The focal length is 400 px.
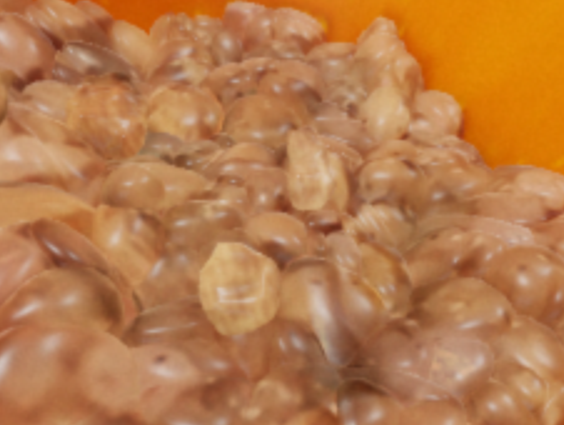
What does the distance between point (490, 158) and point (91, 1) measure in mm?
207

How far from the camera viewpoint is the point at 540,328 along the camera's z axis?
99mm

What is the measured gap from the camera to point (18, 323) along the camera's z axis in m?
0.079

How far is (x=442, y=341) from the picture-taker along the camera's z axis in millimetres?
101

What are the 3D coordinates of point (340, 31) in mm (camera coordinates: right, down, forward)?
(33, -87, 239)

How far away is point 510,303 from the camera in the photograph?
0.104 meters

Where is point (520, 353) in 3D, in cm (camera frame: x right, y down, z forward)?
(6.1, 3.7, 9.2)

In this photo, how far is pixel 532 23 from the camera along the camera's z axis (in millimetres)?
173

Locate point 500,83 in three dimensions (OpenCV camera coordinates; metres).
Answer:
(0.098, -0.051, 0.188)

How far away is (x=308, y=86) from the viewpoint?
0.207 meters

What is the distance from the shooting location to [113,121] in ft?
0.531

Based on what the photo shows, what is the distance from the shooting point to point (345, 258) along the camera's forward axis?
0.421ft

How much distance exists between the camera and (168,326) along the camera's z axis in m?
0.100

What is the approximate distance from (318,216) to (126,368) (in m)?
0.080
